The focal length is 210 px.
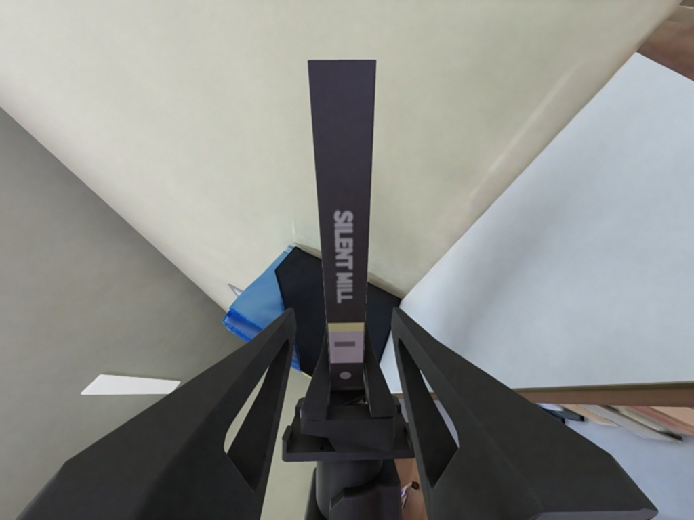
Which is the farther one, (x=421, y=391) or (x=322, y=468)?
(x=322, y=468)

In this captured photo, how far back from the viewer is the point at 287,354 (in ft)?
0.310

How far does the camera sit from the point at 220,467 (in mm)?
48

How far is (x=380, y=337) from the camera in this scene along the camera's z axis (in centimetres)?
48.1

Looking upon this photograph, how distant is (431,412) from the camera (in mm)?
81

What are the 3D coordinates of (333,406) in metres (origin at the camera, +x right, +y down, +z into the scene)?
(-0.012, 0.122, 0.171)

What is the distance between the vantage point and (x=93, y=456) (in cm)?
3.6

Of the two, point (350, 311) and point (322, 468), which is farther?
point (322, 468)

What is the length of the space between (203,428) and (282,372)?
0.049 metres

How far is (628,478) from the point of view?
3.3 cm

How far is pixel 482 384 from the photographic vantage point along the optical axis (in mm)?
52

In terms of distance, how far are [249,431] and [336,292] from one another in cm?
7.4

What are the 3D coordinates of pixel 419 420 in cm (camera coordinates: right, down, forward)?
(2.8, 6.2, 7.9)

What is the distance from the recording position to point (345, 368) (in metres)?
0.162

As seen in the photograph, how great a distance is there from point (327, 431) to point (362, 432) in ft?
0.085

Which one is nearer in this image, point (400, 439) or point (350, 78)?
point (350, 78)

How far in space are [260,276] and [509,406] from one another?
52.5cm
